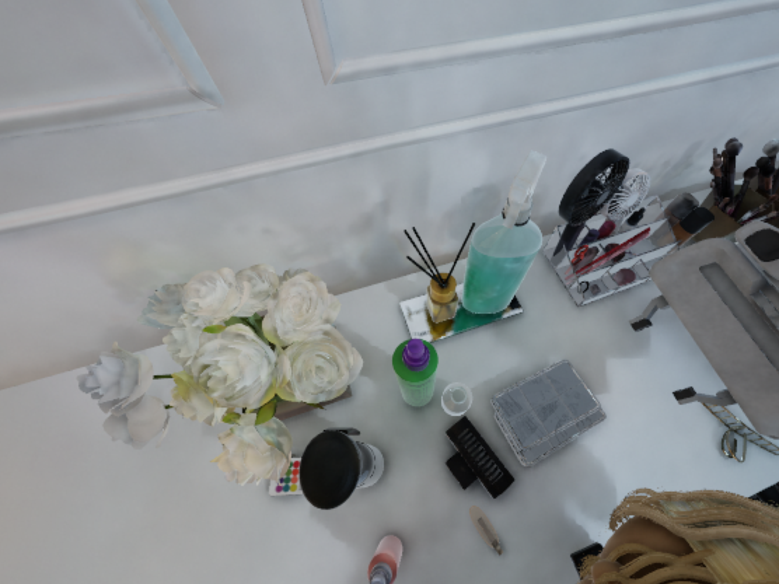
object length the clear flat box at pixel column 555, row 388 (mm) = 128
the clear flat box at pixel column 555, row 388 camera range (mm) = 402
